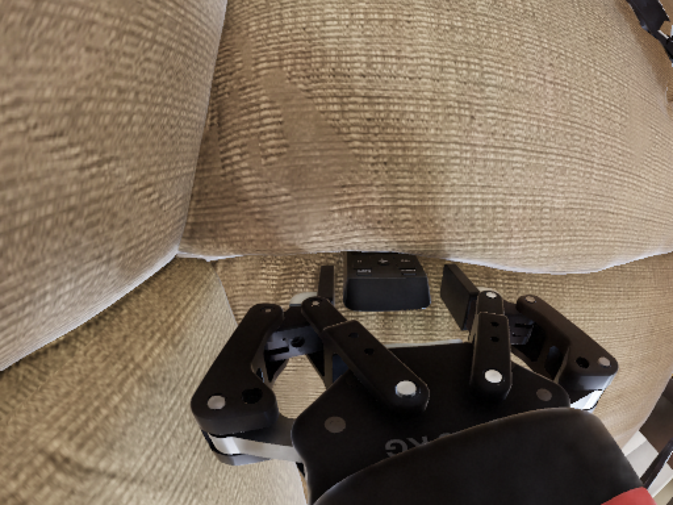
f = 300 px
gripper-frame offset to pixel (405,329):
1.9 centimeters to the right, 5.0 centimeters down, 1.5 centimeters forward
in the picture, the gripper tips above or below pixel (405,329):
Above
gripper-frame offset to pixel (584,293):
18.9 centimeters to the right, 3.1 centimeters down, 1.6 centimeters forward
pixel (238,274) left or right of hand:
Left
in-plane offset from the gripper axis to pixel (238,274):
10.0 centimeters to the left, 1.6 centimeters down
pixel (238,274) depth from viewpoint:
20.7 centimeters
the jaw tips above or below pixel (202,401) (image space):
Above
